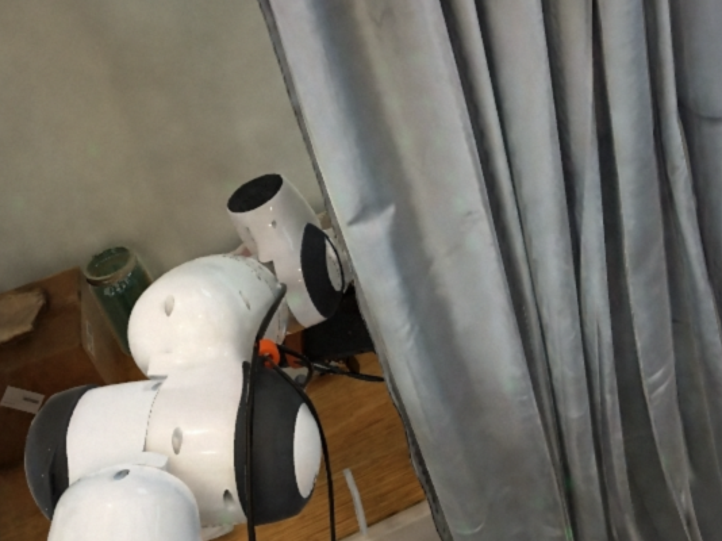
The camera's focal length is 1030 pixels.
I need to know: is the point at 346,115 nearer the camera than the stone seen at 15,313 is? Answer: yes
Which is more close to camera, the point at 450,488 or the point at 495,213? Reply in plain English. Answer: When the point at 450,488 and the point at 495,213 are compared by distance to the camera, the closer is the point at 495,213.
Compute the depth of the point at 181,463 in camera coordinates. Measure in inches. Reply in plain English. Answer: Seen from the camera, the point at 181,463 lies at a depth of 28.0 inches.
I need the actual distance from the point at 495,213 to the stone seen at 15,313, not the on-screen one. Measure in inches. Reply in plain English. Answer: The distance from the point at 495,213 to the stone seen at 15,313 is 38.0 inches.
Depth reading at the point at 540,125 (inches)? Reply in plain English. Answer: The distance from the camera to the point at 540,125 is 29.8 inches.
